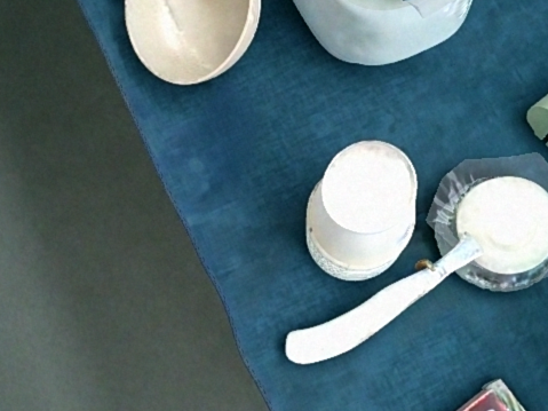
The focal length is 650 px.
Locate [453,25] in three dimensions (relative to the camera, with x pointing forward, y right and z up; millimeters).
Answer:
(451, 124, 124)

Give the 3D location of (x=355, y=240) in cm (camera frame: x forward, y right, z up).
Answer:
(38.7, 4.8, -2.1)

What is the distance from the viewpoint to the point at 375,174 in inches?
14.79

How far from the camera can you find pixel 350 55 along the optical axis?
478 mm

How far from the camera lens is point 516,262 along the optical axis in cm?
44.4

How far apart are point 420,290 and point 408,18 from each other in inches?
6.96

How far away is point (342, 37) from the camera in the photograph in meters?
0.468

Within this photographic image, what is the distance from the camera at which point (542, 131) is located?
19.10 inches

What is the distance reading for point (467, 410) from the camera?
43.4cm

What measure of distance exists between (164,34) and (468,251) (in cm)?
28.5

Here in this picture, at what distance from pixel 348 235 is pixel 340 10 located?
0.155 meters

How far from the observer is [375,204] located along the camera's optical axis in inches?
14.63

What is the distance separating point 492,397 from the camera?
0.435m

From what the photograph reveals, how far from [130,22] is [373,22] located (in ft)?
0.630
